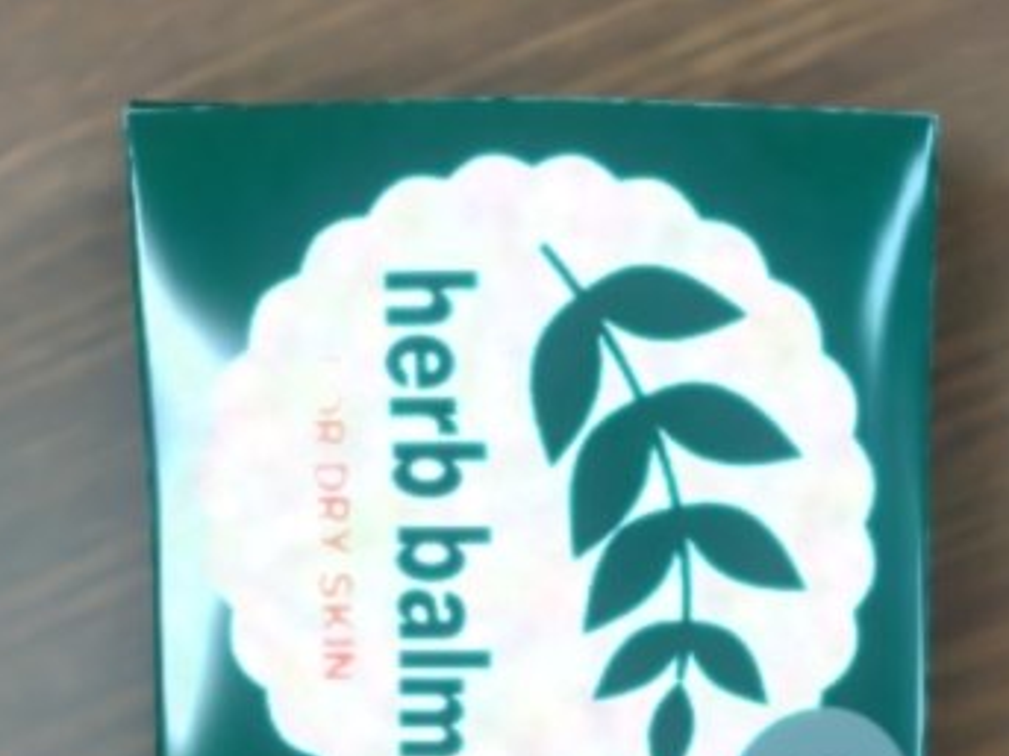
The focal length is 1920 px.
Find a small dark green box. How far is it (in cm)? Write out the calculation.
Location: (695, 366)
Edges: (150, 507), (929, 511)
Apparent size = √((929 − 150)² + (511 − 507)²) = 779 px
Actual size ≈ 6.0 cm
Depth = focal length × actual size ÷ apparent size = 1920 × 6.0 ÷ 779 = 14.8 cm
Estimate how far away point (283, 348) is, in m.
0.15
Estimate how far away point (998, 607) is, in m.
0.17
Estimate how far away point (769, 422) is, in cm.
14.7
